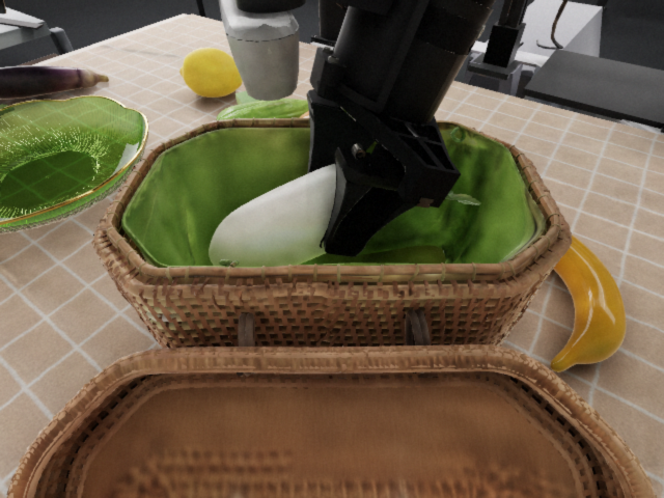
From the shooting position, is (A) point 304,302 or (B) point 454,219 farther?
(B) point 454,219

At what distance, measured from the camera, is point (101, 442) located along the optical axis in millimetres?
190

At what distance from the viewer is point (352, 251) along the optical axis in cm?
23.9

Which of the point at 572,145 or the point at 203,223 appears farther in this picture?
the point at 572,145

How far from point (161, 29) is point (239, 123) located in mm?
678

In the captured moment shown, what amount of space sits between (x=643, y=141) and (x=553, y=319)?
33.7 cm

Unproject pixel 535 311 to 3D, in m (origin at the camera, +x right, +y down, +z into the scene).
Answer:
(0.168, 0.052, 0.310)

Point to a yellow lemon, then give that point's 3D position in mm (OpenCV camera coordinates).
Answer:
(209, 81), at (-174, -237, 532)

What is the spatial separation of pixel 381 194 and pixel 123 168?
0.300 metres

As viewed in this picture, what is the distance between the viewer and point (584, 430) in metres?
0.158

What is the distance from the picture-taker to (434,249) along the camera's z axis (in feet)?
1.135

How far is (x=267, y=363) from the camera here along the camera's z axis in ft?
0.559

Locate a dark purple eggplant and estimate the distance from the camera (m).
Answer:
(59, 82), 0.568 m

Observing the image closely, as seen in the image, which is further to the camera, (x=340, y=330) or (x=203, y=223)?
(x=203, y=223)

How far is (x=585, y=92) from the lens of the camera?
1.867 feet

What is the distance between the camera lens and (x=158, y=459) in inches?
7.32

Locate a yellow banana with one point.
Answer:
[589, 298]

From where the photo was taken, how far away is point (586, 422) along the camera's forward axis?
158 mm

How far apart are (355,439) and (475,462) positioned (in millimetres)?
57

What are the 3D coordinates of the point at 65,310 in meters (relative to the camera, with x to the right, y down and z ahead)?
(-0.223, 0.052, 0.316)
